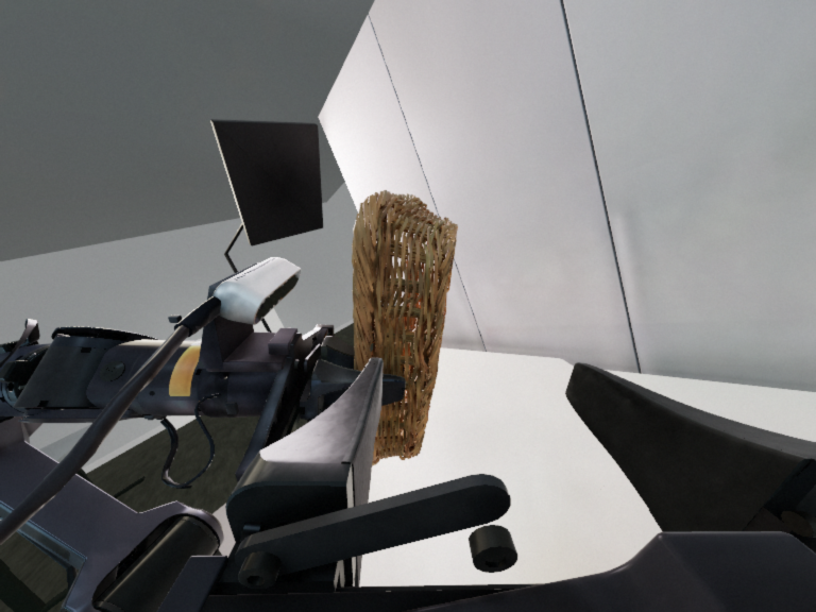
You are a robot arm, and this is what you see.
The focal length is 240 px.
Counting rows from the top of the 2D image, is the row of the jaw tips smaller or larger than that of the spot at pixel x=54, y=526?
Smaller

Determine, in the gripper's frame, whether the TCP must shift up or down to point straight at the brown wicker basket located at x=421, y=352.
Down

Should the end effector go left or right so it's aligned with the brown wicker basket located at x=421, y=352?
Left

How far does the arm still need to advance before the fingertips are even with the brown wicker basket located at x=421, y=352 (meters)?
0.069 meters

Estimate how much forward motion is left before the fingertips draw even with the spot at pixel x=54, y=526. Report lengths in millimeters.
54 millimeters

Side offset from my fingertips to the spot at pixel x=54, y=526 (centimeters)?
38.1 centimeters left

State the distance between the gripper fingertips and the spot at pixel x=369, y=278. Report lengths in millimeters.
92 millimeters

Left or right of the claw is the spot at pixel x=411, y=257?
Left

